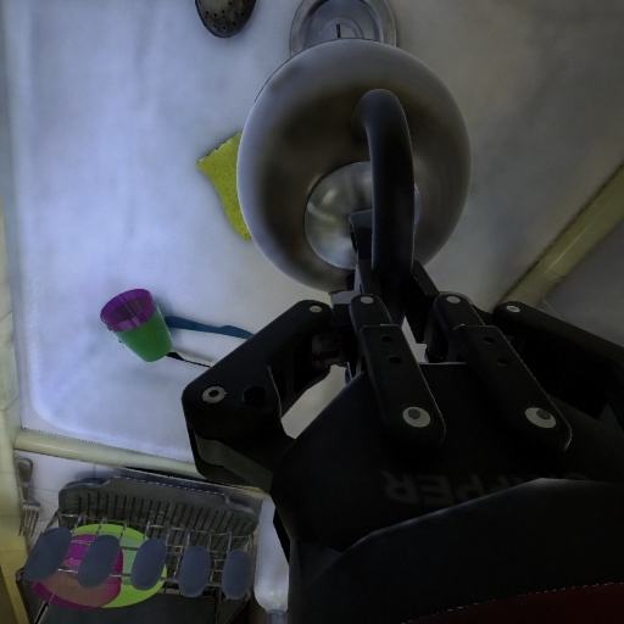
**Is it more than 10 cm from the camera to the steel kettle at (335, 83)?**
Yep.

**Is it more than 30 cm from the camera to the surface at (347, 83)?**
Nope.

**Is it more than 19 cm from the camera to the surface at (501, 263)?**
Yep.

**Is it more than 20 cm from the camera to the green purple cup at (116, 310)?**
Yep.

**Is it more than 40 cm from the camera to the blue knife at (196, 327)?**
Yep.

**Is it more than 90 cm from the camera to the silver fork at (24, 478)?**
Nope.

